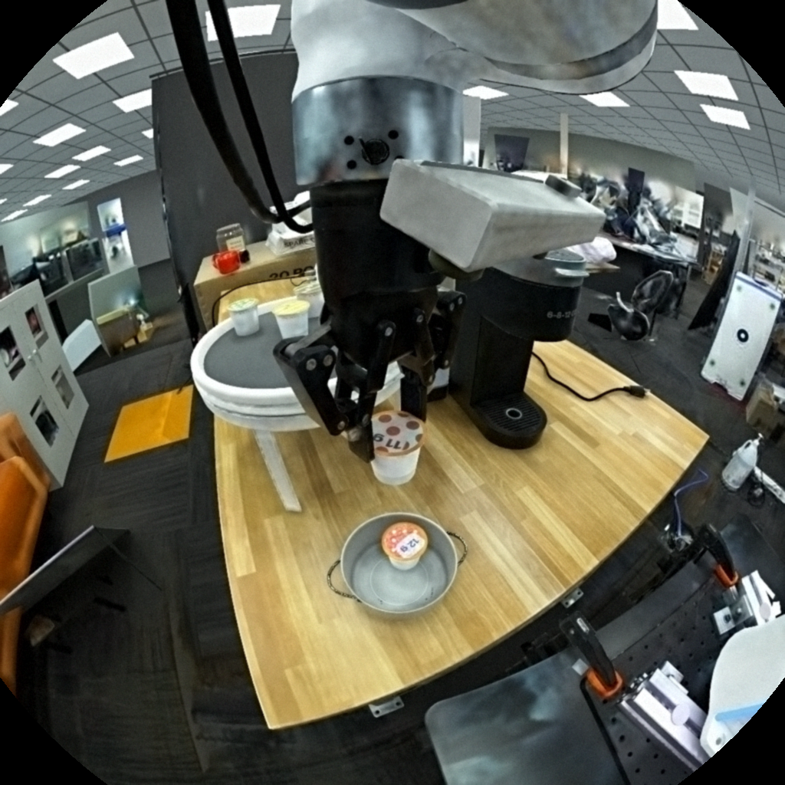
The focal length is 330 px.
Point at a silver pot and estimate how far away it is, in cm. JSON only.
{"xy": [423, 586], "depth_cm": 33.7}
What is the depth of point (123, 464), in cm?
141.8
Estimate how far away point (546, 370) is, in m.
0.693
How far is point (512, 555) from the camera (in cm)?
36.4
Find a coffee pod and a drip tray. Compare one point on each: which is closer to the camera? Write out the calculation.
Coffee pod: at (403, 453), depth ≈ 23.0 cm
Drip tray: at (503, 414), depth ≈ 54.9 cm
Comparison: 23.0 < 54.9
Answer: coffee pod
